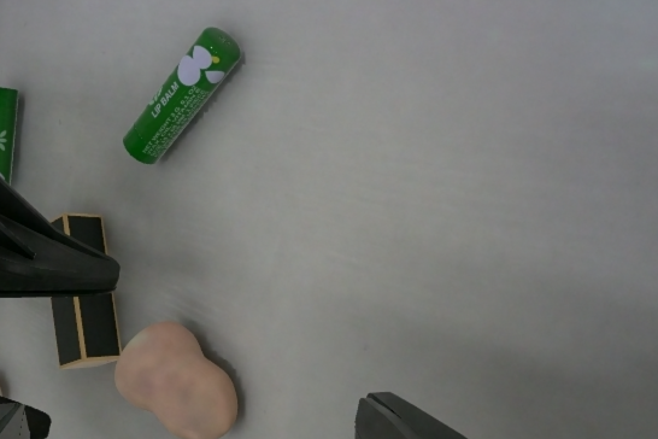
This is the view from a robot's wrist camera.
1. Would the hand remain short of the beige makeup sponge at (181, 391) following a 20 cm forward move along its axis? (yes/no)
no
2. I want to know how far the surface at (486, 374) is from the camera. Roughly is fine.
about 28 cm
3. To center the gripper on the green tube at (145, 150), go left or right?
left
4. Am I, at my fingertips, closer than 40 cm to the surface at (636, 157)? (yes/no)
yes
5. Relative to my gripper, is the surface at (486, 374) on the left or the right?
right
